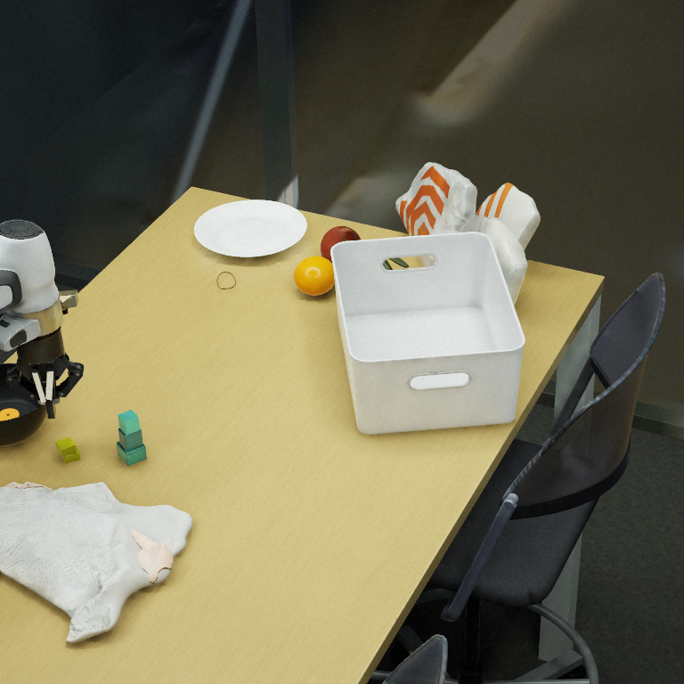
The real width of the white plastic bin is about 0.31 metres.
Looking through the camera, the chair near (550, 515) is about 3.05 metres away.
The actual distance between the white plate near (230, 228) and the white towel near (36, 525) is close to 0.99 metres.
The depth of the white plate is 3.38 metres.
